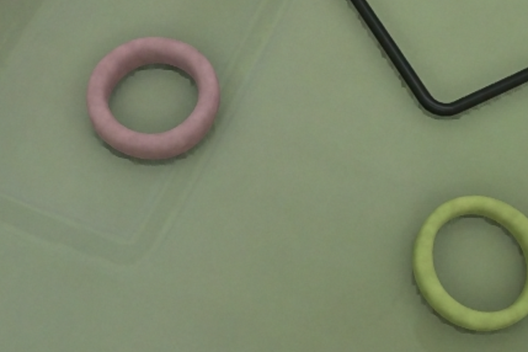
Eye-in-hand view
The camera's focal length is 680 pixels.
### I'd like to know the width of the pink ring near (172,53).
roughly 4.1cm

